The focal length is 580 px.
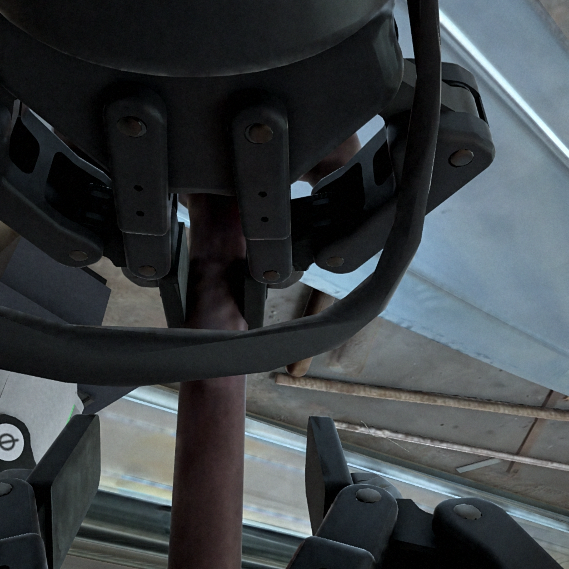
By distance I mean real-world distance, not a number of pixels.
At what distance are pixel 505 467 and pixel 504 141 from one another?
936mm

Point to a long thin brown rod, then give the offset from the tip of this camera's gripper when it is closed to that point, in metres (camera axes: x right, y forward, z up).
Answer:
(313, 384), offset (0.068, 0.769, -0.117)

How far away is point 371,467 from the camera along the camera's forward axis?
39.67 inches

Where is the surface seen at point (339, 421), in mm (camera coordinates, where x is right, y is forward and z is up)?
(97, 1028, -243)

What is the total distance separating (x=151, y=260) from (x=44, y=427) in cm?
48.0

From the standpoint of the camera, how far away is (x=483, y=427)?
3.471 ft

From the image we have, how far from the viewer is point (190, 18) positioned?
0.08m

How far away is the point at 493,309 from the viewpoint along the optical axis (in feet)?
1.93

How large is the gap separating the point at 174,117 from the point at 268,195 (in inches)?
1.06

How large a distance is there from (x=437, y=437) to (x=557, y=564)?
1.04m

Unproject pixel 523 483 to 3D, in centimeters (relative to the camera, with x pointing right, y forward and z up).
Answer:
(49.9, 120.8, -41.6)

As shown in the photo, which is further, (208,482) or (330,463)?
(208,482)

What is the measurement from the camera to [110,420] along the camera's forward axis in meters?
0.88

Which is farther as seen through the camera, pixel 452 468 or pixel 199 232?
pixel 452 468

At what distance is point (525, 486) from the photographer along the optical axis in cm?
121.7

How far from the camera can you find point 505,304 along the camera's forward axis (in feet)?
1.92

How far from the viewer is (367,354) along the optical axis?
908 mm

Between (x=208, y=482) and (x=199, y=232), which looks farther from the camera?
(x=199, y=232)
